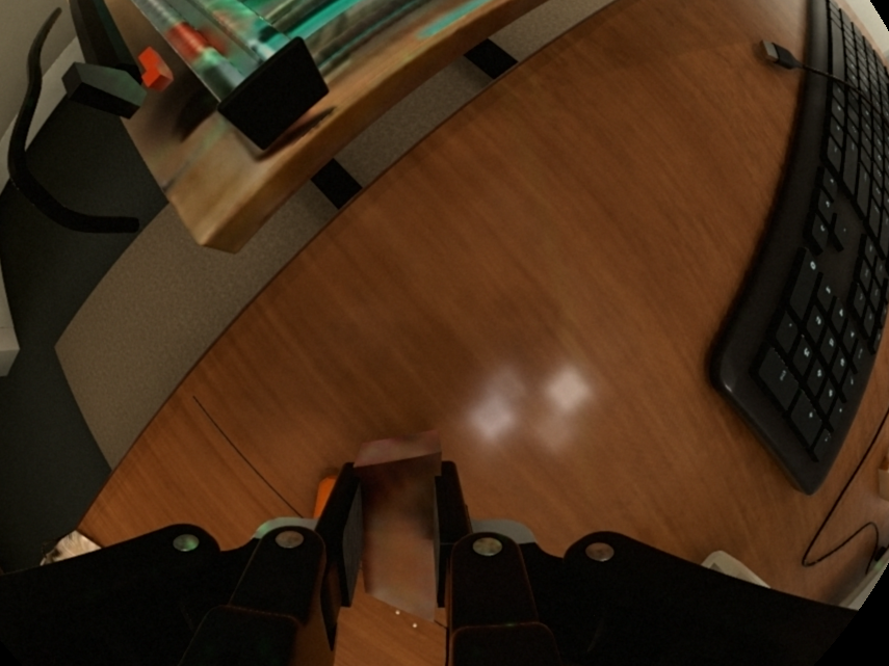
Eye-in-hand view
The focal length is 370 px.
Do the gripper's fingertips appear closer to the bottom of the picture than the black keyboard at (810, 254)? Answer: Yes.
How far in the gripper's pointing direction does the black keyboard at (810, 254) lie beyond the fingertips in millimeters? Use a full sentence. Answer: The fingertips would come level with the black keyboard at (810, 254) after a forward move of 13 mm.
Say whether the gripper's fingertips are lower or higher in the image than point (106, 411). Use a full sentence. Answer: The gripper's fingertips are lower in the image.
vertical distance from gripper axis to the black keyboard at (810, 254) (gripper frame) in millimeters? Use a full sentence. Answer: Aligning the fingers with the black keyboard at (810, 254), as seen in the wrist camera, takes a vertical move of 76 mm up.
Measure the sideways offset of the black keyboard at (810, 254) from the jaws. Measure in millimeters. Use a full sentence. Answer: To line the gripper up with the black keyboard at (810, 254), it needs to move 197 mm to the right.
